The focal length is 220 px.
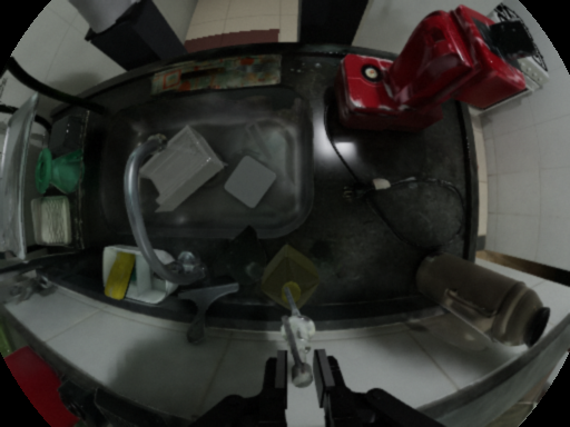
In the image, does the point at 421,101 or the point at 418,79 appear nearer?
the point at 418,79

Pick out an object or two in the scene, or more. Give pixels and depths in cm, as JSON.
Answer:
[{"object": "red coffee machine", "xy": [367, 95], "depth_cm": 29.5}, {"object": "patterned dish cloth", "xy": [172, 82], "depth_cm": 39.4}, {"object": "light grey lid", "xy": [246, 179], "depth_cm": 54.4}, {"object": "beige thermos flask", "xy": [475, 288], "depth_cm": 22.9}, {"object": "soap pump", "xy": [301, 344], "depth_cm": 13.7}]

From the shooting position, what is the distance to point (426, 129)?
1.293ft

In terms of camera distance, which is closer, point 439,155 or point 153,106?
point 439,155

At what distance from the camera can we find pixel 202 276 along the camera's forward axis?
0.351m

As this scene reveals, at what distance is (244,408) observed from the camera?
7.3cm

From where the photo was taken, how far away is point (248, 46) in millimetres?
377

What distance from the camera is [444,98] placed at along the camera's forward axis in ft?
0.749

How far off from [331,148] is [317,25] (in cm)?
32.5

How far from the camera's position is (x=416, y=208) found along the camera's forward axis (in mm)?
403

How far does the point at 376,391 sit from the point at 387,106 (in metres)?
0.360

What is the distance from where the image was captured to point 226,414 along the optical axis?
67 mm

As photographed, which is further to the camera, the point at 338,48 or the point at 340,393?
the point at 338,48

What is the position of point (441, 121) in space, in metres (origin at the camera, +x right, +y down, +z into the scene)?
(0.370, -0.217, 0.392)

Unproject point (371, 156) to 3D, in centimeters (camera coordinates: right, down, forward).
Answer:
(17.1, -11.4, 40.0)

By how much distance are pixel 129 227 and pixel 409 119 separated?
70.3 centimetres

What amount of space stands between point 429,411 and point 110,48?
93.6 cm

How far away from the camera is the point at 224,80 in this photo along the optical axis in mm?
390
